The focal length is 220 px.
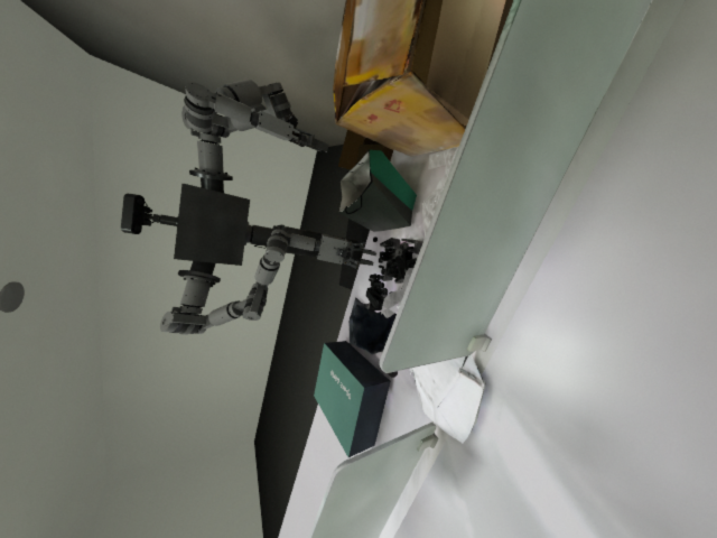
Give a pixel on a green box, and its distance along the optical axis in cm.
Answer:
(376, 401), 76.9 cm

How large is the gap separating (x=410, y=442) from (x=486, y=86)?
0.715 metres

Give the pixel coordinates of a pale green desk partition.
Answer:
(560, 104)

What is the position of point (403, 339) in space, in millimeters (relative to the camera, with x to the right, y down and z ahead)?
(77, 118, 379)

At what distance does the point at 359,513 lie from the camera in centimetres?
58.2

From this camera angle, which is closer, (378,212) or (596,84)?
(596,84)

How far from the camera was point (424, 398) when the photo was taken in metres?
0.626

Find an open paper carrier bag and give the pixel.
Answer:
(381, 213)

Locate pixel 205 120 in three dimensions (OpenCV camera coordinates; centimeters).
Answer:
(-42.5, -41.3, 62.3)

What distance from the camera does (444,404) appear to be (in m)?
0.563

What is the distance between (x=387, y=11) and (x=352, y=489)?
98.2cm

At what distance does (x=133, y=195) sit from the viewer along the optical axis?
86.6 centimetres

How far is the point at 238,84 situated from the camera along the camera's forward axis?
0.667 meters

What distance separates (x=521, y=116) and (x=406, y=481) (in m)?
0.912

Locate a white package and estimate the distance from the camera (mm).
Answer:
(450,410), 547 mm

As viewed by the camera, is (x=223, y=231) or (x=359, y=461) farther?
(x=223, y=231)

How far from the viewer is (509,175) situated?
349 millimetres

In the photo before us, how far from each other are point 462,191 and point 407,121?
0.372 meters

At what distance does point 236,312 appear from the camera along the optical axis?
93.1 cm

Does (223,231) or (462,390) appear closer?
(462,390)

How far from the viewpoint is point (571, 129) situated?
384 mm
